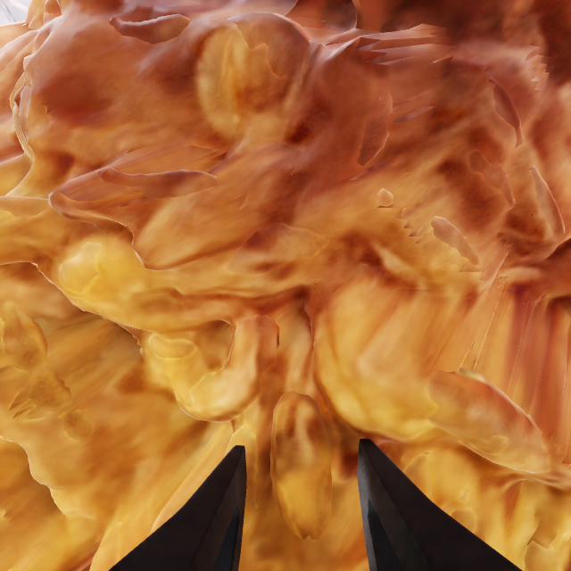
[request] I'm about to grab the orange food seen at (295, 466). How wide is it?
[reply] 1.8 cm
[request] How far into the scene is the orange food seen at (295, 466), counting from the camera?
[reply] Roughly 10.2 cm.
